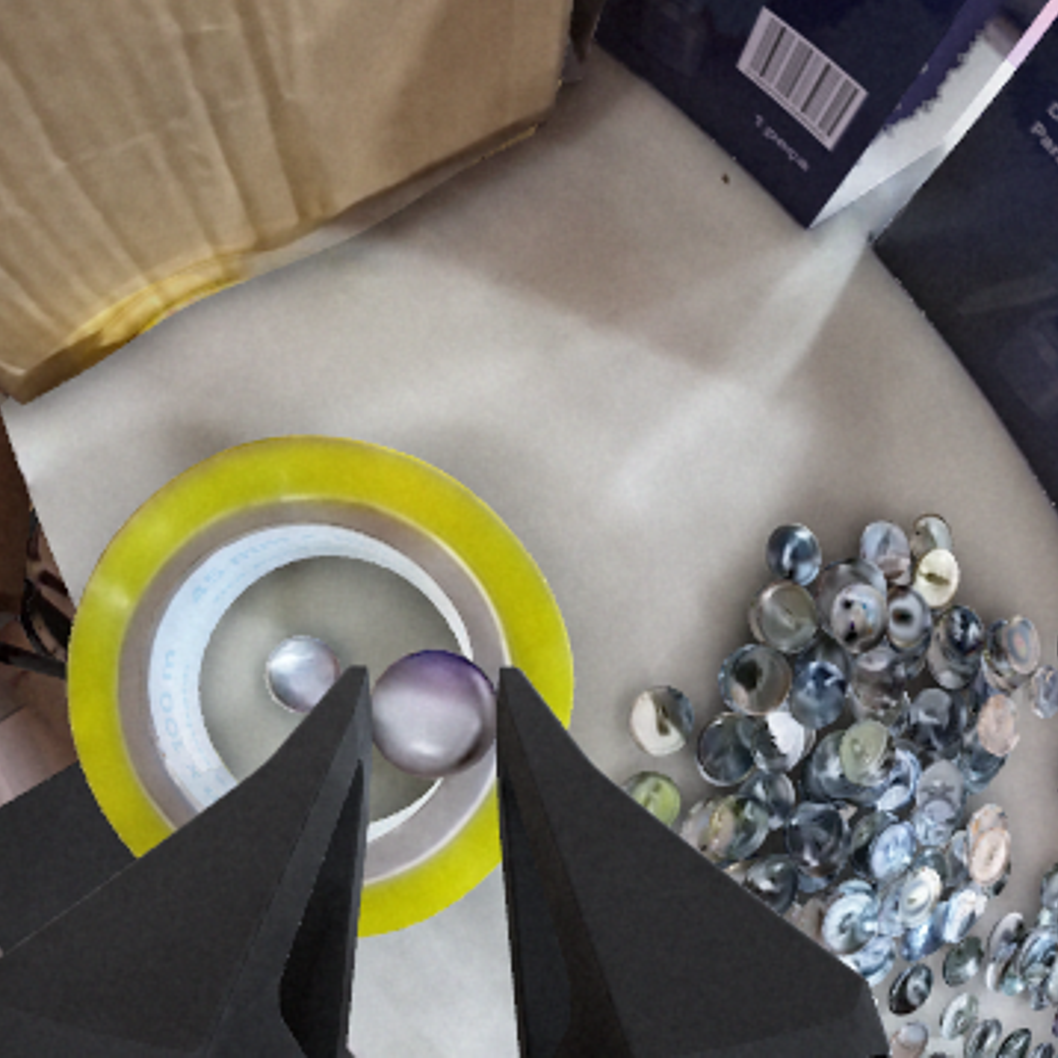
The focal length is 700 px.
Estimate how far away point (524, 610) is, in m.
0.156
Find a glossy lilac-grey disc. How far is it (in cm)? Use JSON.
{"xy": [427, 731], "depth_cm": 10.6}
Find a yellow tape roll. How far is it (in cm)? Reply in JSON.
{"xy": [223, 551], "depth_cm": 16.1}
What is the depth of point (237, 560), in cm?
17.2
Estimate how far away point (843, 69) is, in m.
0.174
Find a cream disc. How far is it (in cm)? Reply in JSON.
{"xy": [929, 568], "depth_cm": 19.2}
